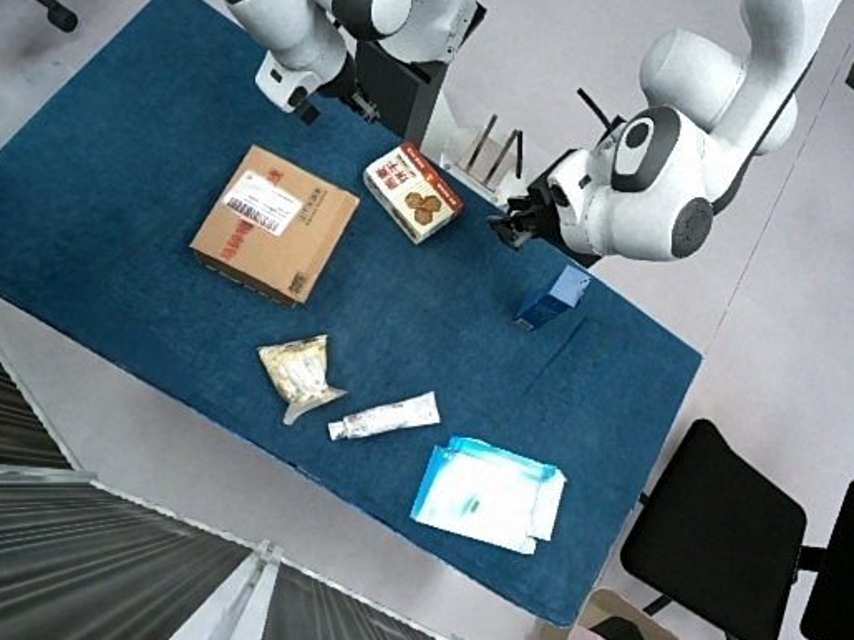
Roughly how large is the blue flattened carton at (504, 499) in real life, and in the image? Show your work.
True span ≈ 24.0 cm
Opposite edges: (426, 473), (555, 516)
Span in the image = √((555 − 426)² + (516 − 473)²) = 136 px
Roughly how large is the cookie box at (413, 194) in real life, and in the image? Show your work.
True span ≈ 15.4 cm
Opposite edges: (382, 157), (441, 226)
Span in the image = √((441 − 382)² + (226 − 157)²) = 91 px
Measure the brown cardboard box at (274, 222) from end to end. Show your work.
True span ≈ 20.8 cm
Opposite edges: (242, 283), (303, 171)
Span in the image = √((303 − 242)² + (283 − 171)²) = 128 px
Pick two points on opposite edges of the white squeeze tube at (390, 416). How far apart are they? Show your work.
True span ≈ 15.9 cm
Opposite edges: (344, 427), (435, 406)
Span in the image = √((435 − 344)² + (427 − 406)²) = 93 px
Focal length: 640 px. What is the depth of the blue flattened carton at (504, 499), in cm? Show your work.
Distance = focal length × true span / span in the image = 640 × 24.0 / 136 = 112.9 cm
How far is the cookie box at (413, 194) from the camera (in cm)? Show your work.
Distance = focal length × true span / span in the image = 640 × 15.4 / 91 = 108.3 cm
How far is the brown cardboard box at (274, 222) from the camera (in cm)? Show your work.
Distance = focal length × true span / span in the image = 640 × 20.8 / 128 = 104.0 cm
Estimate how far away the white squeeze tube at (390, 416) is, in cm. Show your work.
Distance = focal length × true span / span in the image = 640 × 15.9 / 93 = 109.4 cm
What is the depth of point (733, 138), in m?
0.802
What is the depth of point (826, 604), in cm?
139.2
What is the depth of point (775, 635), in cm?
151.7
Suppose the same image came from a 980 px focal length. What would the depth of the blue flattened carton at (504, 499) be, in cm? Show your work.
Distance = focal length × true span / span in the image = 980 × 24.0 / 136 = 172.9 cm
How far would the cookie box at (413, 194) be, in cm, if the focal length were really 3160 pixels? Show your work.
Distance = focal length × true span / span in the image = 3160 × 15.4 / 91 = 534.8 cm
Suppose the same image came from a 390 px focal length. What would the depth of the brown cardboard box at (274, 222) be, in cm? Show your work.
Distance = focal length × true span / span in the image = 390 × 20.8 / 128 = 63.4 cm
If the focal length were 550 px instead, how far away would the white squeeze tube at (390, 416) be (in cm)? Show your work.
Distance = focal length × true span / span in the image = 550 × 15.9 / 93 = 94.0 cm
